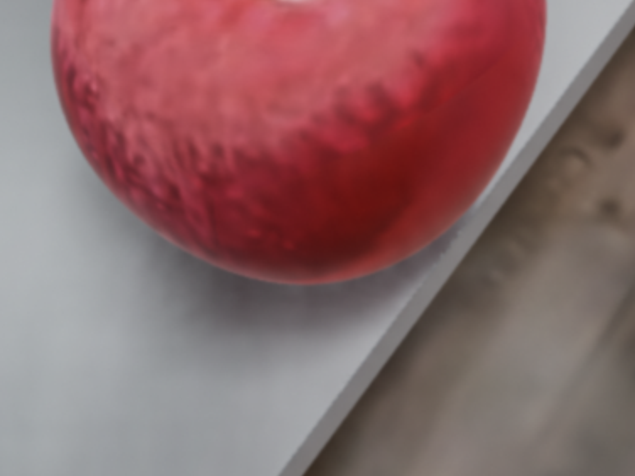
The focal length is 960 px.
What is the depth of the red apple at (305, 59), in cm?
13.1
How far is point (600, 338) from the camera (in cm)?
92.1
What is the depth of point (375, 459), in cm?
88.2
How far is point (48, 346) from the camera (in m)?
0.17
